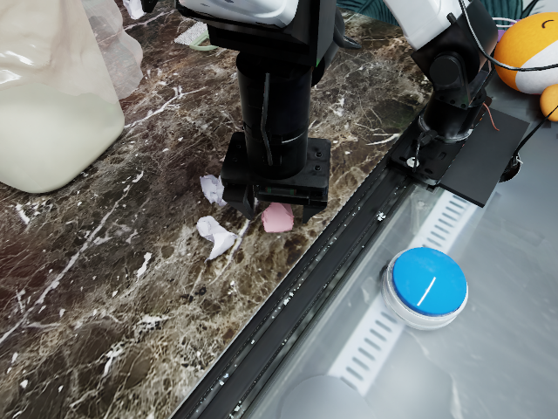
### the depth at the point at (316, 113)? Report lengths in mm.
544

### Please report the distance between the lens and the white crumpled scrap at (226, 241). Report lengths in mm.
393

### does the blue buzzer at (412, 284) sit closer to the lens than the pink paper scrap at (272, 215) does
yes

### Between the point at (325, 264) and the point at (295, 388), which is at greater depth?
point at (325, 264)

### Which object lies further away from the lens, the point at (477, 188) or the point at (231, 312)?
point at (477, 188)

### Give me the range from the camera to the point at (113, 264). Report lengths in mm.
405

